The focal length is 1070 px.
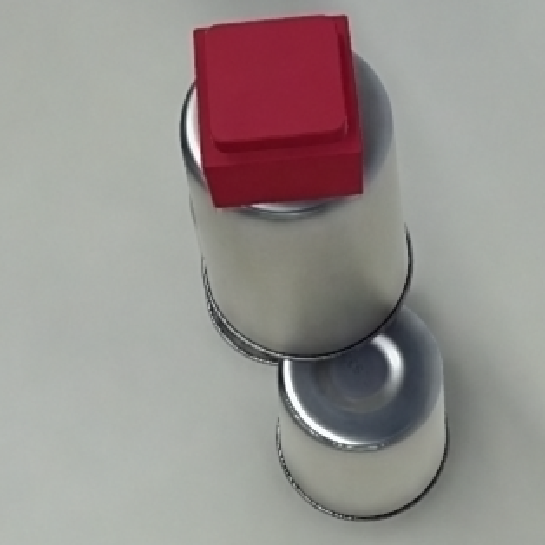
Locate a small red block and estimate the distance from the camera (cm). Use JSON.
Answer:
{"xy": [288, 89], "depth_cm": 20.8}

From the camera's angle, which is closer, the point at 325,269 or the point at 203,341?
the point at 325,269

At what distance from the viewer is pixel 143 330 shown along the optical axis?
0.396 metres

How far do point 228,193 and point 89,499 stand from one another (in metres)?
0.190

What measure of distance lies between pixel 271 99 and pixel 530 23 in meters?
0.254

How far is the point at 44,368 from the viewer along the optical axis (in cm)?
39.4

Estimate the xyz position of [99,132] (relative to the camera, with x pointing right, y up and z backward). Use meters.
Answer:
(-0.067, 0.054, -0.428)

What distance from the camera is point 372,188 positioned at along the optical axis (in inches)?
9.11

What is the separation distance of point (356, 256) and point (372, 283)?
0.86 inches

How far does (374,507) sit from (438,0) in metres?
0.210

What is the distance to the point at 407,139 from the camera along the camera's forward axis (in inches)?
16.35

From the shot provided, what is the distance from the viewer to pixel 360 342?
29.8 cm

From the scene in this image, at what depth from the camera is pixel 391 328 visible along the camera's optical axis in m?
0.301

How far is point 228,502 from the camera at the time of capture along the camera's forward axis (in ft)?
1.215

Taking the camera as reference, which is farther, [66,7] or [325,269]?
[66,7]

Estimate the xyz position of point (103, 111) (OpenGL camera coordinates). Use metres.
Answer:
(-0.066, 0.063, -0.431)

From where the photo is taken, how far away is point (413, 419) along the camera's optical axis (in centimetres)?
29.1

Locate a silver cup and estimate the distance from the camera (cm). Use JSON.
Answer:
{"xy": [370, 420], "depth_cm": 29.2}
